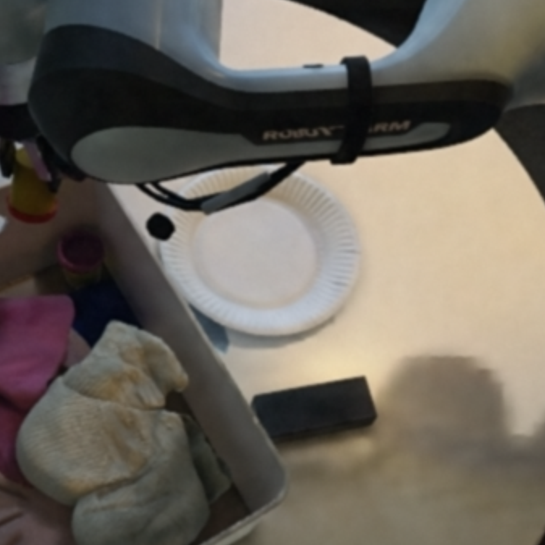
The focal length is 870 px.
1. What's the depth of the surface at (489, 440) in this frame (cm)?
93.6 cm
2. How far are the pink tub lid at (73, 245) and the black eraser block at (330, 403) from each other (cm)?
31.4 cm
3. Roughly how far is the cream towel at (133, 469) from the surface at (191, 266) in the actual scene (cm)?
28.6 cm
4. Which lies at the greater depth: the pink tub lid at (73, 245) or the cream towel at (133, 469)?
The pink tub lid
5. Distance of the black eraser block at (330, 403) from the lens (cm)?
89.9 cm
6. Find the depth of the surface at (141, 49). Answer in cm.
43.8 cm
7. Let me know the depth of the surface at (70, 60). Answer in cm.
43.7 cm
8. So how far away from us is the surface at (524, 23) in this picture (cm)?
47.9 cm
